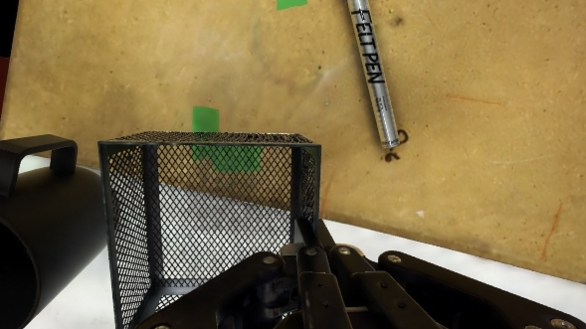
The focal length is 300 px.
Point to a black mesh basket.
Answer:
[152,208]

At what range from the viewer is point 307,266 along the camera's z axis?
111 millimetres

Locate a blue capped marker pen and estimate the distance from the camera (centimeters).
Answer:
(371, 67), 23.1 centimeters

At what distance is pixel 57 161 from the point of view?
0.628 feet

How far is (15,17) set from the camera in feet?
1.064

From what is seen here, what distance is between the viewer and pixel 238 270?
4.14 inches

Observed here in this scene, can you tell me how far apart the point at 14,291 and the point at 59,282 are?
0.192 feet

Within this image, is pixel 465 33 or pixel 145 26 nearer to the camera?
pixel 145 26

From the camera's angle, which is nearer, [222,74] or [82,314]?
[222,74]

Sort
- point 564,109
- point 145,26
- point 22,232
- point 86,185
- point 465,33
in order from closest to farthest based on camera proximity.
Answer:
1. point 22,232
2. point 86,185
3. point 145,26
4. point 465,33
5. point 564,109

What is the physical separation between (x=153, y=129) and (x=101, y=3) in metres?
0.102

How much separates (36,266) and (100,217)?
63mm

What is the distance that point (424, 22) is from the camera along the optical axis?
0.800ft

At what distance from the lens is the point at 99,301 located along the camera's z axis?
0.827ft

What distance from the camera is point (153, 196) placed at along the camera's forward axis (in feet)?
0.613

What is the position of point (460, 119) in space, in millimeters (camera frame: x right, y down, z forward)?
(139, -38, 264)

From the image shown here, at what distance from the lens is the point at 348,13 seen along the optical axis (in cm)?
23.5

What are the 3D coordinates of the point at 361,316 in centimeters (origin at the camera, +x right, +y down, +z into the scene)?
(2.0, 4.5, 9.0)

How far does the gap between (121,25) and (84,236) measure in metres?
0.158
